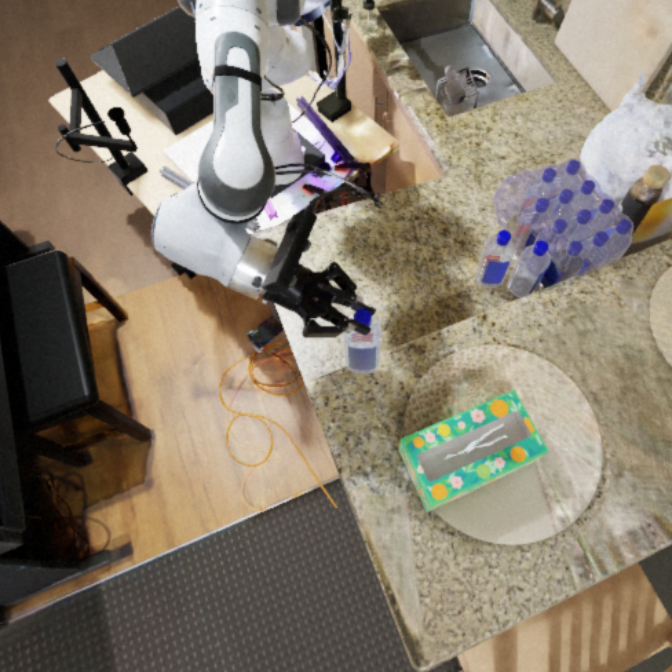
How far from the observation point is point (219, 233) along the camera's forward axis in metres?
0.767

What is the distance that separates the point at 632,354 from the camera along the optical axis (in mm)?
1029

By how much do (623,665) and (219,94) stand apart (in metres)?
1.358

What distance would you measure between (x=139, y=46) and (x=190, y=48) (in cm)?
18.3

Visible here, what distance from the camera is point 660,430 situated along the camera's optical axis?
0.962 m

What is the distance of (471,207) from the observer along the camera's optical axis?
4.428ft

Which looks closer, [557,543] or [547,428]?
[557,543]

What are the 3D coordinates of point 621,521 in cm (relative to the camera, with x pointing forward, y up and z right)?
(90.2, -33.3, 51.4)

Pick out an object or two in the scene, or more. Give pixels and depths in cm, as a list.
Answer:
- green tissue box (467, 427): 89.7 cm
- black angular equipment (164, 46): 153.7 cm
- water bottle (364, 357): 91.8 cm

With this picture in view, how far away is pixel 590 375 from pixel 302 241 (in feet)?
2.156

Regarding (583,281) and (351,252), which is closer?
(583,281)

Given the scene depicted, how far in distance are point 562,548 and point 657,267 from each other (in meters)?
0.652

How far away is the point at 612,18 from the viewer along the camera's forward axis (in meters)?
1.358

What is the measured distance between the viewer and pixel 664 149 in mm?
1186

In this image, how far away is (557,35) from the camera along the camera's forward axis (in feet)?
5.134

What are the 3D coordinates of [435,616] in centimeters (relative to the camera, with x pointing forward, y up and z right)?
(86.8, -46.8, 16.9)

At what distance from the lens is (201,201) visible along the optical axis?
770 millimetres

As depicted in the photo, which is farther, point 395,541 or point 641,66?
point 641,66
